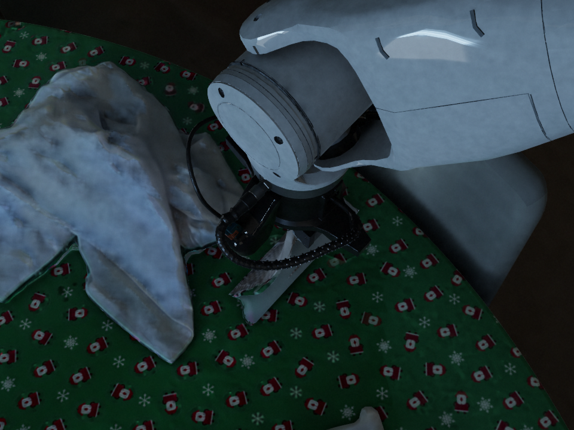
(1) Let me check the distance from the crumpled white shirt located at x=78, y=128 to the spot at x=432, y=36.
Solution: 466 millimeters
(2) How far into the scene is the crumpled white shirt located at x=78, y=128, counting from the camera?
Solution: 695 millimeters
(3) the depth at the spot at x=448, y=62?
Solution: 323 millimeters
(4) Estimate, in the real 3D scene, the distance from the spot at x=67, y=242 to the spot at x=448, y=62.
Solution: 547 millimeters
